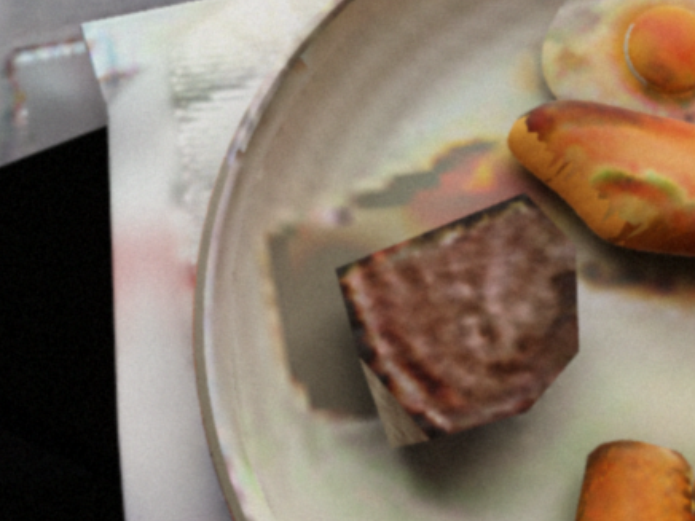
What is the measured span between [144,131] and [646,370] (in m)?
0.12

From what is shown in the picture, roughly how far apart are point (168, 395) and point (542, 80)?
0.11m

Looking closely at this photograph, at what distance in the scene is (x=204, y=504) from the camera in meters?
0.25

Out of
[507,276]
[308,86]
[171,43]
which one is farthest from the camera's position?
[171,43]

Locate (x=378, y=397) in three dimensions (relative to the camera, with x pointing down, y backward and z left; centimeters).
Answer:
(2.6, -22.5, -0.6)

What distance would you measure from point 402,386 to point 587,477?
43 millimetres

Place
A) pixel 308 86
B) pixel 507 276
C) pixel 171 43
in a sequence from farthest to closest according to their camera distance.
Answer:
1. pixel 171 43
2. pixel 308 86
3. pixel 507 276

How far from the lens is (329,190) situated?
0.25 metres

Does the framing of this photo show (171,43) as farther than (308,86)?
Yes

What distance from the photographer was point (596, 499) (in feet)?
0.74

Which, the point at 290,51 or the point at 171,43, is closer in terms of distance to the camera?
the point at 290,51

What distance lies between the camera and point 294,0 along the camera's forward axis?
0.28 meters

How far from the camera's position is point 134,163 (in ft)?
0.88

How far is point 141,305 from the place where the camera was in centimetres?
25.9

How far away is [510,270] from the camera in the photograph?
0.23 metres

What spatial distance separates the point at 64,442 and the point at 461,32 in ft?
2.00

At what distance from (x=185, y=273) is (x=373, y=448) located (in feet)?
0.19

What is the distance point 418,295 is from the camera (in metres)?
0.23

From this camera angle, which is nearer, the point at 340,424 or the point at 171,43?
the point at 340,424

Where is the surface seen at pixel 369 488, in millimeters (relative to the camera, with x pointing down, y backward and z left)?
(46, -239, -4)

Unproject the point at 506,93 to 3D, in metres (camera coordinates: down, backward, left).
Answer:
(-0.038, -0.266, -0.036)

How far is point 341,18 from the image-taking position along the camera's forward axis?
25.0 centimetres

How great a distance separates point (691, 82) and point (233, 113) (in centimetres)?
10.3
